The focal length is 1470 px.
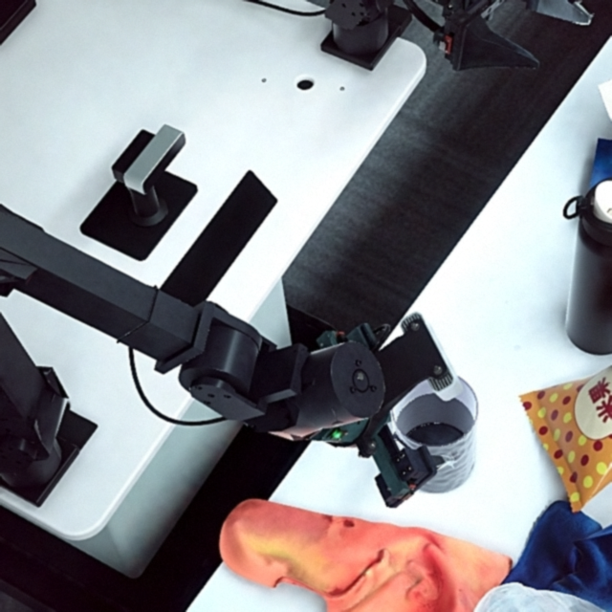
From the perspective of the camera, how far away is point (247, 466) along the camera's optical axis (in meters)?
2.041

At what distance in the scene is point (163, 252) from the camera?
5.042 feet

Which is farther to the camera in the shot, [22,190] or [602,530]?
[22,190]

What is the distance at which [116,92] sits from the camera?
1.659 meters

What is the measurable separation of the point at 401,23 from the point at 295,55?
0.126 metres

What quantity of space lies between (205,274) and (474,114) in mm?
1165

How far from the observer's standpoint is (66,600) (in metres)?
2.000

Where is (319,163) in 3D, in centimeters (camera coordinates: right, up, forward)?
(1.5, 15.3, 158.4)

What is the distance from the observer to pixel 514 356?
1.445m

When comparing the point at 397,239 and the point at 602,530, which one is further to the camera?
the point at 397,239

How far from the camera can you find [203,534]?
1.992 m

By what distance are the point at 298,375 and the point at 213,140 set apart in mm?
533

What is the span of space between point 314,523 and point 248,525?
61 mm

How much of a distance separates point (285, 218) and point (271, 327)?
1.573ft

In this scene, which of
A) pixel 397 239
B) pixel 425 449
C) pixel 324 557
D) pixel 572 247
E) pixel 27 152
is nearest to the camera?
pixel 425 449

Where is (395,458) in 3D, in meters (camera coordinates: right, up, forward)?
(0.075, -0.127, 1.231)

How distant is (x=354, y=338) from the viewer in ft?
4.274

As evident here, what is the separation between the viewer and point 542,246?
4.957ft

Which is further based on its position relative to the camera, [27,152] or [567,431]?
[27,152]

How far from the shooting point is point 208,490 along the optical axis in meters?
2.026

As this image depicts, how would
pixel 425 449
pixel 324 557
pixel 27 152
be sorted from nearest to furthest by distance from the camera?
1. pixel 425 449
2. pixel 324 557
3. pixel 27 152

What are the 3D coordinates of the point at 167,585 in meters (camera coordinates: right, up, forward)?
(-0.183, -0.371, 1.956)

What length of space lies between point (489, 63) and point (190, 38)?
412 mm
